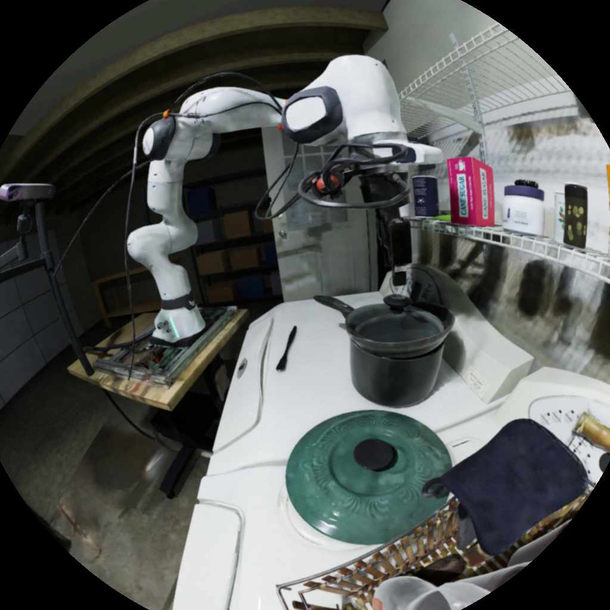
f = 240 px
[INFO] point-to-point distance the dark oven mitt located at (502, 483)–the dark cylindrical container located at (565, 240) (inches): 13
[INFO] depth order the wicker basket located at (417, 532) vs the spot at pixel (348, 329) - farther: spot at pixel (348, 329)
[INFO] depth order the pink box located at (470, 183) vs the dark cylindrical container located at (565, 240) - farther: pink box
[INFO] the dark oven mitt located at (502, 483) distance from lens (inches): 5
[INFO] estimated depth of the white washing machine lid located at (209, 548) (inches): 7
[INFO] the spot at pixel (317, 202) depth (inches): 7
